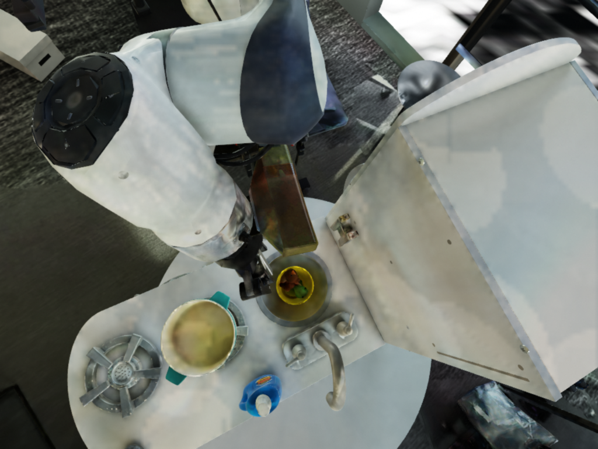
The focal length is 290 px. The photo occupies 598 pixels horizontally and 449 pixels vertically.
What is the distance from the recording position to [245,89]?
8.25 inches

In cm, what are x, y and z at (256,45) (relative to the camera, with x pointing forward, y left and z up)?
(20.1, 2.9, 12.2)

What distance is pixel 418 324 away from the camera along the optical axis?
0.435 m

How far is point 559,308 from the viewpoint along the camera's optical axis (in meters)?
0.273

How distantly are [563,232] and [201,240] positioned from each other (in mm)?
352

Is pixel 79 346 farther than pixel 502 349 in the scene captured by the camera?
Yes

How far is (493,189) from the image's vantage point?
0.973 feet

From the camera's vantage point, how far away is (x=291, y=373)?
580 mm

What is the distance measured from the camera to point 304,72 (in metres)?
0.209

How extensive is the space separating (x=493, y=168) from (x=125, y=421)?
2.289 ft

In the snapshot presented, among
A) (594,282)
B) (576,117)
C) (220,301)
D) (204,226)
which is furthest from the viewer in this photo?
(220,301)

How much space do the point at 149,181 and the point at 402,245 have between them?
31.3 centimetres

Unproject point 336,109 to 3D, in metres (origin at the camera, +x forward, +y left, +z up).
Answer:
(1.097, -0.139, 0.429)

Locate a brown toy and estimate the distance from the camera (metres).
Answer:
(284,283), 0.629 metres

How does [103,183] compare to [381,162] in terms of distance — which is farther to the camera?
[381,162]

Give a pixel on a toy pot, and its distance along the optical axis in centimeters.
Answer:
(195,341), 55.0 centimeters

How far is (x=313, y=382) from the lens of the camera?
581 mm

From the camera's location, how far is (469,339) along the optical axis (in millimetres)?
332

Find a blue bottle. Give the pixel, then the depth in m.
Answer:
[258,384], 0.524 m

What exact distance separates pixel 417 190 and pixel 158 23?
1.257 m
